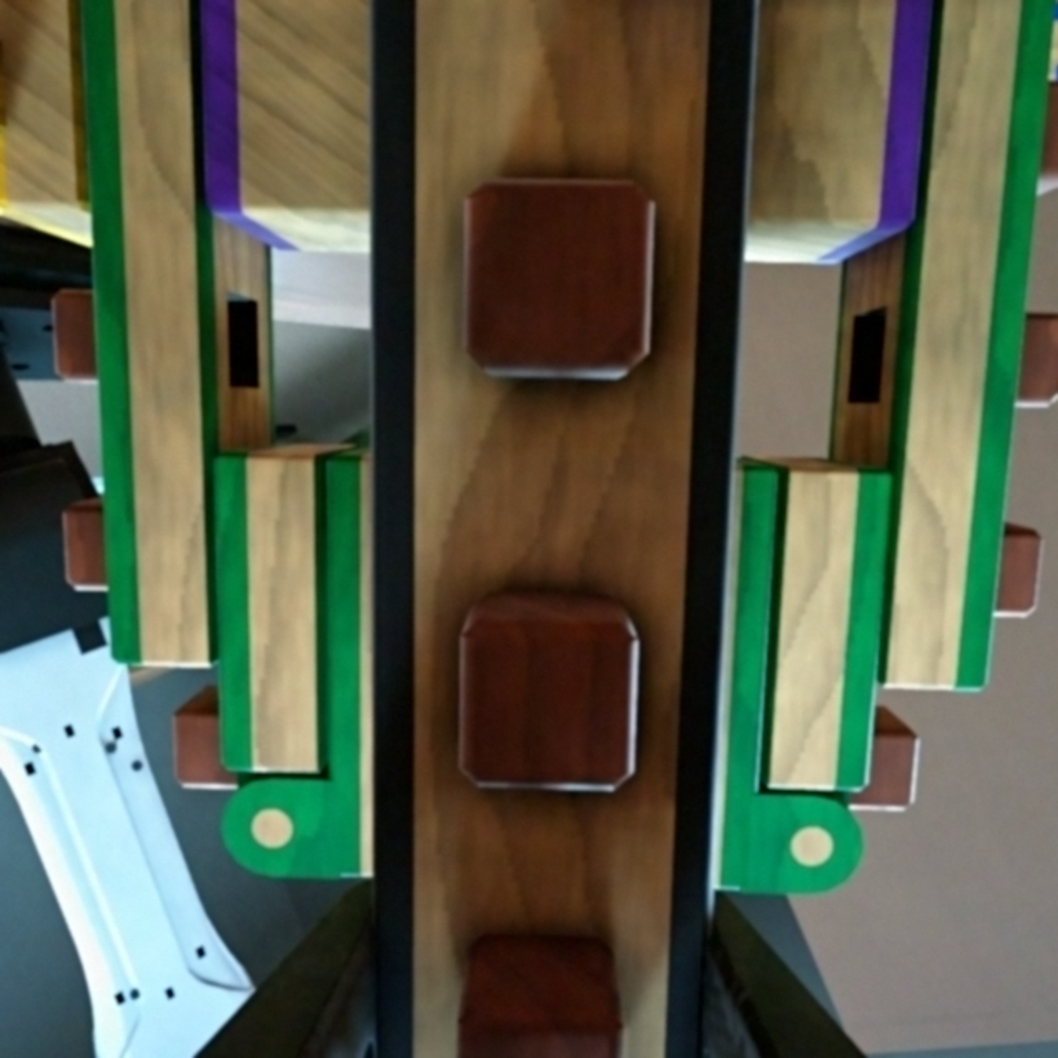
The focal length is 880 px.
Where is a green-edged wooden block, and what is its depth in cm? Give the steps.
Location: (178, 350)
Edges: (54, 335), (274, 331)
Apparent size = √((274 - 54)² + (335 - 331)²) = 220 px
True size ≈ 3.3 cm
Distance from the camera = focal length · true size / apparent size = 880 · 3.3 / 220 = 13.2 cm
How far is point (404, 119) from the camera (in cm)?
7.1
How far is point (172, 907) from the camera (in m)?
0.36
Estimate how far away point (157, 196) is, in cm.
11.8
